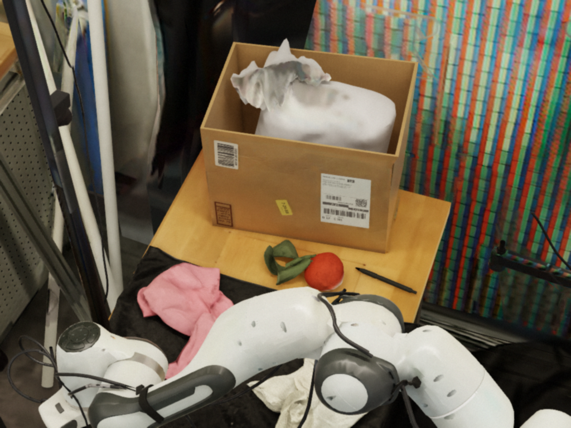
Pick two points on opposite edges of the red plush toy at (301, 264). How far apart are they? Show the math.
True span: about 17.1 cm
Edges: (264, 260), (343, 270)
Span in the image = sqrt((343 - 264)^2 + (270 - 260)^2) = 80 px
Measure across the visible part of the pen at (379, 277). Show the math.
True span: about 14.0 cm
Edges: (355, 267), (416, 293)
Span in the image = sqrt((416 - 355)^2 + (293 - 267)^2) = 66 px
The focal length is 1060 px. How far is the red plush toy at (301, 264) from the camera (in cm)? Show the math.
Depth = focal length * true span / span in the image = 1060 * 17.1 / 80 = 226.6 cm
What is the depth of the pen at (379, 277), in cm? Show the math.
Depth = focal length * true span / span in the image = 1060 * 14.0 / 66 = 224.8 cm
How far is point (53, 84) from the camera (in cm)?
266.2
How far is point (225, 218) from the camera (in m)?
2.283
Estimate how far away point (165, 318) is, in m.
2.124
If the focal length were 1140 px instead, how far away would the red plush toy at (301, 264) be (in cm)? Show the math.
Depth = focal length * true span / span in the image = 1140 * 17.1 / 80 = 243.7 cm
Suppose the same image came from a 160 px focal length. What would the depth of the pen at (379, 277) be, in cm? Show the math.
Depth = focal length * true span / span in the image = 160 * 14.0 / 66 = 33.9 cm
